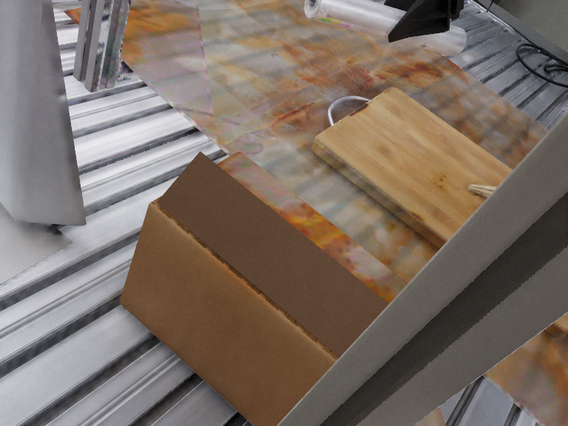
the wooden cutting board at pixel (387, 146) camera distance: 24.9 in.
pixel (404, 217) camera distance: 22.2 in.
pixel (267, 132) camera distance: 23.1 in.
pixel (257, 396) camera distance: 13.0 in.
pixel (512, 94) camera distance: 38.2 in.
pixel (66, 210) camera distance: 14.7 in.
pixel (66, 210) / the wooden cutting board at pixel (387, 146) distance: 15.4 in.
